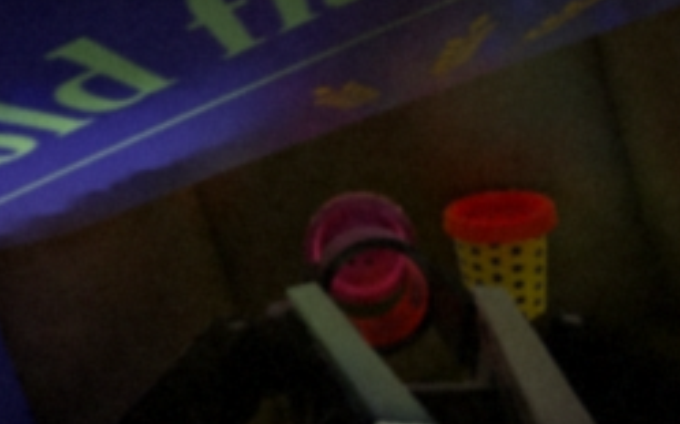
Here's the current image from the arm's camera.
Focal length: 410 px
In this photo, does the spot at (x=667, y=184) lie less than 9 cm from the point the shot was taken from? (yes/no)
no
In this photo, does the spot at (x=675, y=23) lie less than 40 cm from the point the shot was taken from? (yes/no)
yes
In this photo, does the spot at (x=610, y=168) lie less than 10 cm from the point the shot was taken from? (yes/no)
no
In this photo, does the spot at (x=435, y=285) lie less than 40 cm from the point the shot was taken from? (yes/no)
yes
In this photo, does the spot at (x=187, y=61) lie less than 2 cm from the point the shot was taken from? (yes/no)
no
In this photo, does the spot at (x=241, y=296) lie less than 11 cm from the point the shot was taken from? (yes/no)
no
